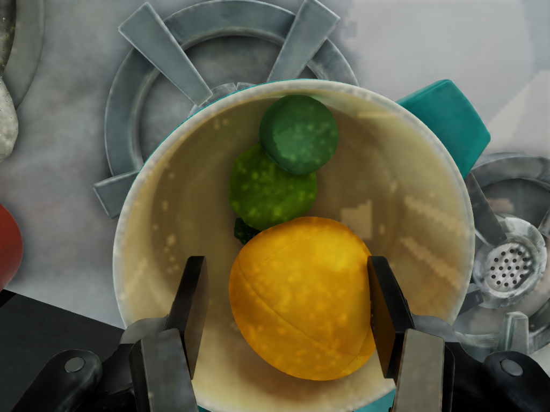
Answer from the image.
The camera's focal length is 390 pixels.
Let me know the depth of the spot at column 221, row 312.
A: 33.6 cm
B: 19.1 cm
B
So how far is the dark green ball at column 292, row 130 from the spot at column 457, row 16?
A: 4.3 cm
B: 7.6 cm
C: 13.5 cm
C
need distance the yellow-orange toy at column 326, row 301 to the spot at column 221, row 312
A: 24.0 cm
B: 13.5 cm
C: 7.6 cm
C
